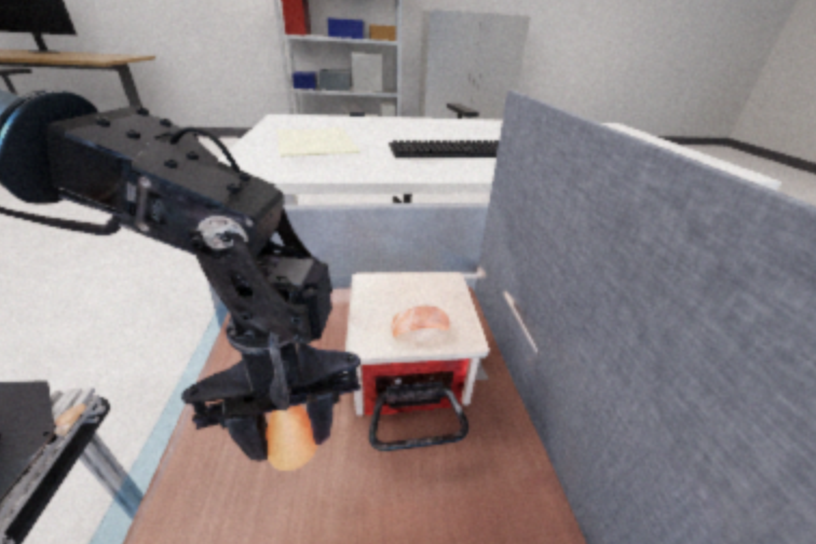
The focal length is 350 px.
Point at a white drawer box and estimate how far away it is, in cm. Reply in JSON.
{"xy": [465, 327], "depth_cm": 38.5}
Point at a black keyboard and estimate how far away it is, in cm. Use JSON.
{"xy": [471, 150], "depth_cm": 101.0}
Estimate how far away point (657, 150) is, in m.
0.23
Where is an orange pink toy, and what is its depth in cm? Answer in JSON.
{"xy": [430, 320], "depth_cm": 35.2}
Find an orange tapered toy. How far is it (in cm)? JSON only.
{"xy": [296, 439], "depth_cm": 24.0}
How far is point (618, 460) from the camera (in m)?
0.28
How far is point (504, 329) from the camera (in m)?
0.51
